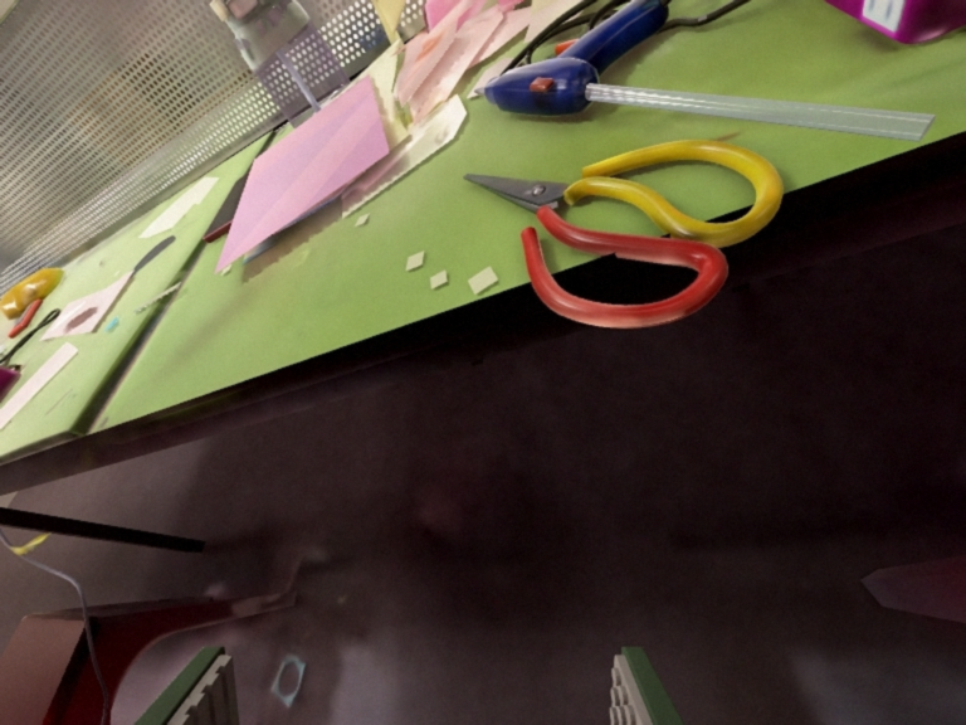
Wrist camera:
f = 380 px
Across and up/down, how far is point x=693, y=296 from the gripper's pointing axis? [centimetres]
9.4 to the right; 9.4 up
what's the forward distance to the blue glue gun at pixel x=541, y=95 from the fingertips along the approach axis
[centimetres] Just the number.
19.0
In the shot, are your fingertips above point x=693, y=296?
no
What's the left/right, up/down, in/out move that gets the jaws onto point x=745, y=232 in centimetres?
11.8 to the right; 11.9 up; 6.5 forward
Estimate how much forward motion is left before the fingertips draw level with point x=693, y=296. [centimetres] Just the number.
5.5
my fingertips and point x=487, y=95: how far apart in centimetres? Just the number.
36.3
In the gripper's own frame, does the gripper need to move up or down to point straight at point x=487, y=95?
up
